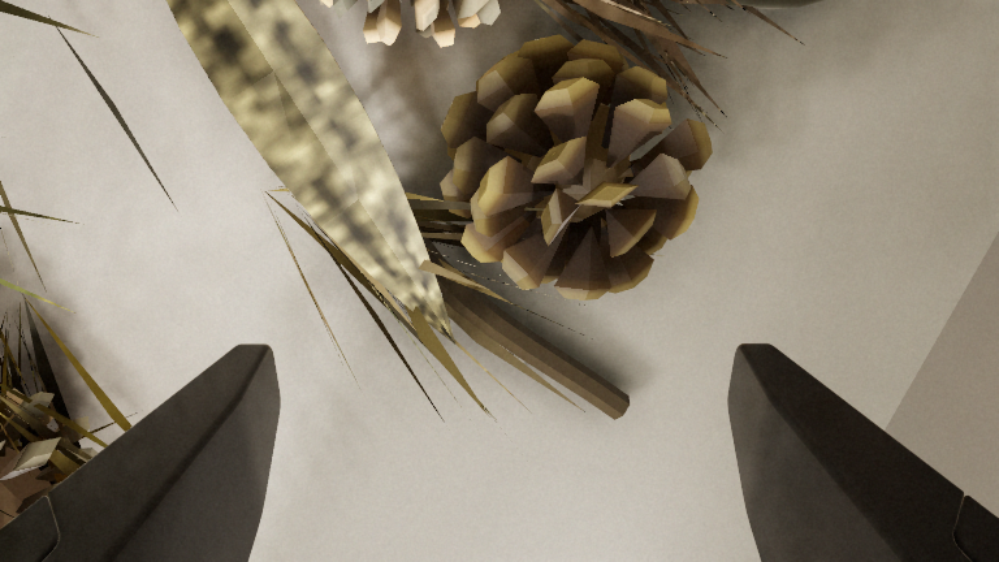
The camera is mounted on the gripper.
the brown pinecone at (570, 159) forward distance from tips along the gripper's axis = 4.4 cm.
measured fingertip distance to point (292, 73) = 6.7 cm.
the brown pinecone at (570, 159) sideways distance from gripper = Right 1.1 cm.
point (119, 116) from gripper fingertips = 8.5 cm.
